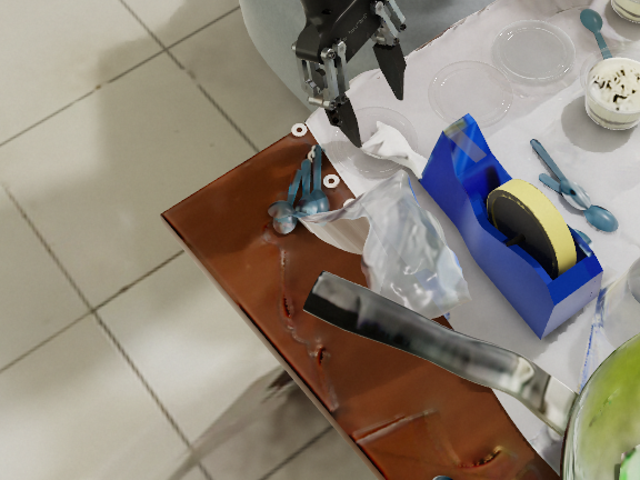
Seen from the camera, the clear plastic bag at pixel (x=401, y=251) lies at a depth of 718 millimetres.
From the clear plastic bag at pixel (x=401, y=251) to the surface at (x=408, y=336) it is 101 millimetres.
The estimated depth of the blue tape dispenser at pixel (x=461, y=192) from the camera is 753 millimetres.
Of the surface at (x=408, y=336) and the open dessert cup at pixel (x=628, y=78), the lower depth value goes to the surface at (x=408, y=336).
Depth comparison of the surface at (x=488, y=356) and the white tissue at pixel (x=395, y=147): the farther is the white tissue at pixel (x=395, y=147).
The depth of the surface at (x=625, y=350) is 647 millimetres.
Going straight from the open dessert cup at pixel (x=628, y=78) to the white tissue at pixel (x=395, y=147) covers 221 millimetres.
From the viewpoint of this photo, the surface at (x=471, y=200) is 743 millimetres away.
